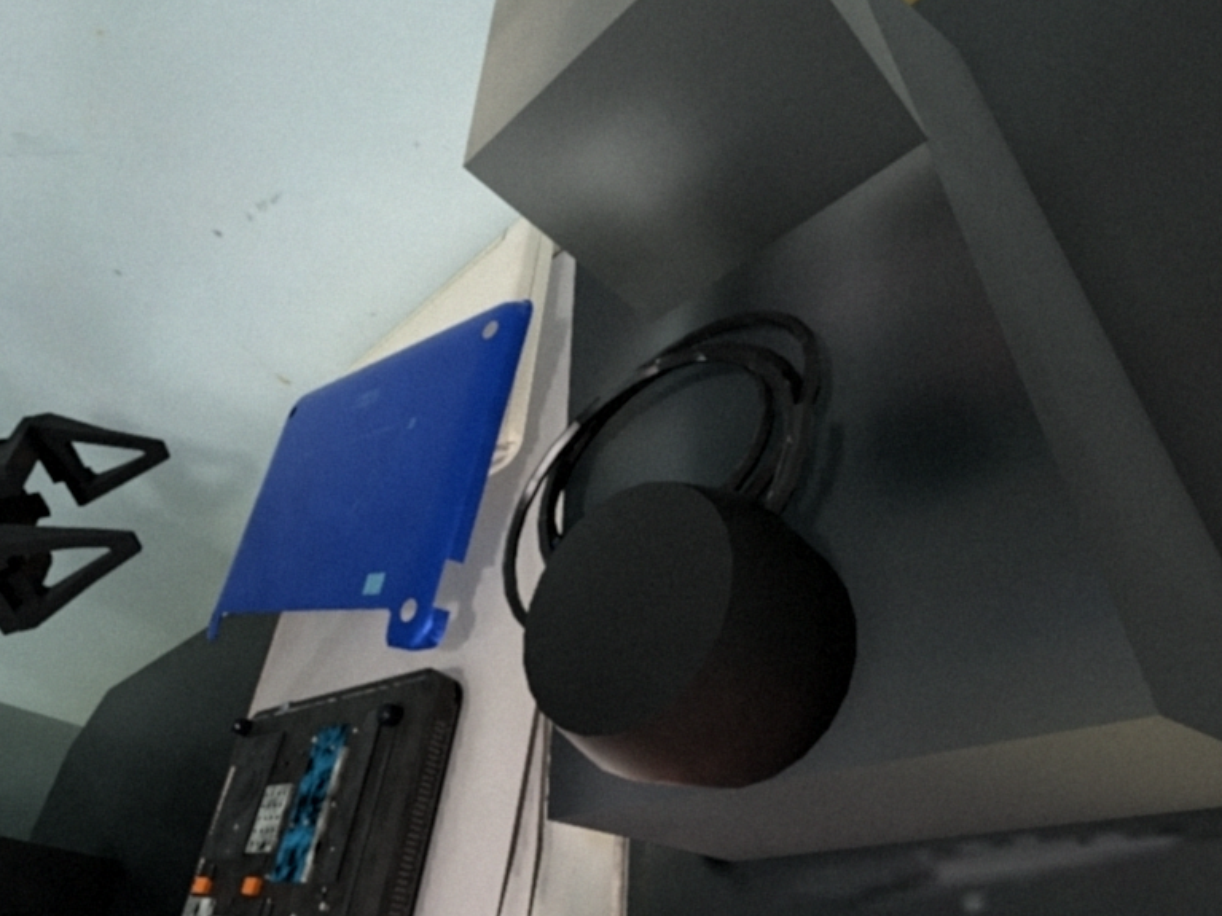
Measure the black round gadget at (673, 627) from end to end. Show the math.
Actual size ~ 6.7 cm
Edges: (568, 531), (809, 751)
Size in the image = sqrt((809 - 568)**2 + (751 - 531)**2) = 326 px
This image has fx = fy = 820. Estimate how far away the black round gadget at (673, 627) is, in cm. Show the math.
Depth = focal length * actual size / size in the image = 820 * 6.7 / 326 = 16.9 cm
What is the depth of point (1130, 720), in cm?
12.3
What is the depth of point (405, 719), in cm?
32.6
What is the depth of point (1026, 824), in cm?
17.2
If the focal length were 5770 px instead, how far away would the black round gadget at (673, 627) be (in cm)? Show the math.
Depth = focal length * actual size / size in the image = 5770 * 6.7 / 326 = 118.6 cm
